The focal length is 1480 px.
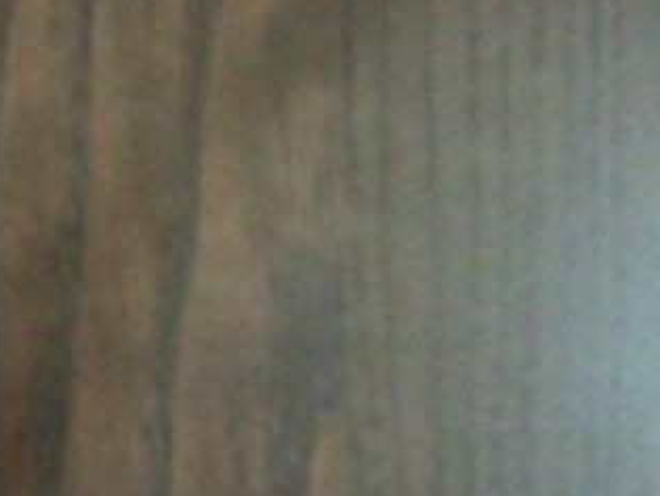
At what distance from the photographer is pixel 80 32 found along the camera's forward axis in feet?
0.626

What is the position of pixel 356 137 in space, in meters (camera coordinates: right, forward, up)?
(0.003, 0.193, 0.014)

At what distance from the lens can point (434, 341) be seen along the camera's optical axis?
195mm

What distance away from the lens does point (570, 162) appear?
7.62 inches

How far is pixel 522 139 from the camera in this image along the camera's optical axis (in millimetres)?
193

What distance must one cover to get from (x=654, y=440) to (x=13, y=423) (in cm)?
8.6

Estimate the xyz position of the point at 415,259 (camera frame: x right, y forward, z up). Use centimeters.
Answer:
(1.1, 19.4, -0.2)

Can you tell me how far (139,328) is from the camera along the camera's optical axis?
19.4cm

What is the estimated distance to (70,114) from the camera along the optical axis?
19.2 cm

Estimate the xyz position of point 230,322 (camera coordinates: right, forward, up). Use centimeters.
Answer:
(-1.3, 19.5, -1.0)

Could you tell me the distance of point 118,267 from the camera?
19.4 centimetres

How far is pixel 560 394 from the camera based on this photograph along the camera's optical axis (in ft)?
0.644

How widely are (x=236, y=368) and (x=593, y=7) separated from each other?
0.215 feet

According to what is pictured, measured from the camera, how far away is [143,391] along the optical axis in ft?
0.640
